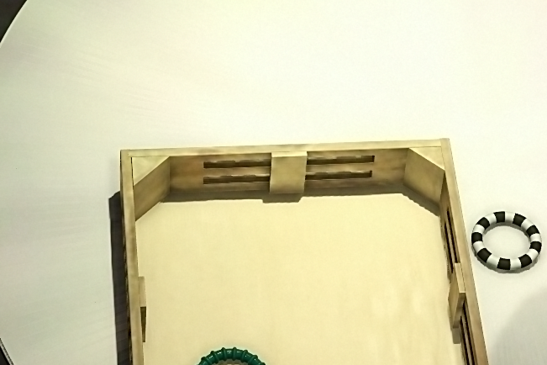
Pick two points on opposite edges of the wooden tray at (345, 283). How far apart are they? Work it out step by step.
Real size ≈ 28.4 cm
Opposite edges: (127, 318), (477, 300)
Size in the image = √((477 - 127)² + (318 - 300)²) = 350 px
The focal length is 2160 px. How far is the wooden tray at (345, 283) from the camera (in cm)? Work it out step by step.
Depth = focal length · real size / size in the image = 2160 · 28.4 / 350 = 175.3 cm
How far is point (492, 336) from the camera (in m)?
1.798
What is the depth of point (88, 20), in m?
1.982
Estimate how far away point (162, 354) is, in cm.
176.2
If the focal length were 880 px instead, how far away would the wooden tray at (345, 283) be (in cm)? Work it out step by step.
Depth = focal length · real size / size in the image = 880 · 28.4 / 350 = 71.4 cm
